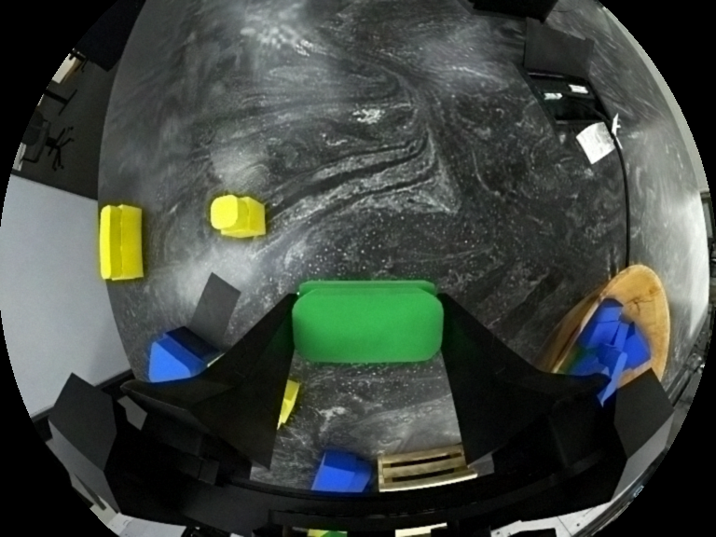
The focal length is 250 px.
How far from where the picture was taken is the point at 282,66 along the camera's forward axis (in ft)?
0.783

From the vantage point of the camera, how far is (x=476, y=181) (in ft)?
0.780

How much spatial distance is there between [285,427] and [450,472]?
0.775 ft

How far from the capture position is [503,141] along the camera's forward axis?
23.5cm

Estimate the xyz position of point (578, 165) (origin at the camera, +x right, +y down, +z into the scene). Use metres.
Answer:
(0.313, -0.146, 0.232)

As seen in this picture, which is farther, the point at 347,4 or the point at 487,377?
the point at 347,4

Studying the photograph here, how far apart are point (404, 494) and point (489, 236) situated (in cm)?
25.2

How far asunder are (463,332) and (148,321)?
37.2cm

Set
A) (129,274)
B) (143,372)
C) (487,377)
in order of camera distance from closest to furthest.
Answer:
(487,377) → (129,274) → (143,372)

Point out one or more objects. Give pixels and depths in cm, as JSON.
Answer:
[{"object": "small yellow block", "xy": [251, 213], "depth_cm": 21.0}, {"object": "green block", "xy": [387, 309], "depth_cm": 9.2}, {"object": "blue block", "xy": [631, 330], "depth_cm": 19.0}, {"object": "socket lid", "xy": [539, 55], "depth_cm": 20.6}]

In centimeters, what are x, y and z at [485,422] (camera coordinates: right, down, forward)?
(4.2, 5.1, 6.3)

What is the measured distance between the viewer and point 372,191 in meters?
0.241

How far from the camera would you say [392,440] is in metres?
0.248

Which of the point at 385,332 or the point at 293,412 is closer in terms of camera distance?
the point at 385,332

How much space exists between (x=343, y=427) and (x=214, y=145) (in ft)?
1.218

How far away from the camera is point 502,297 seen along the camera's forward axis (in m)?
0.240

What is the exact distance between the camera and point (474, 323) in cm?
8.4

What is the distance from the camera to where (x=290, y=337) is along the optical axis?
0.096 metres
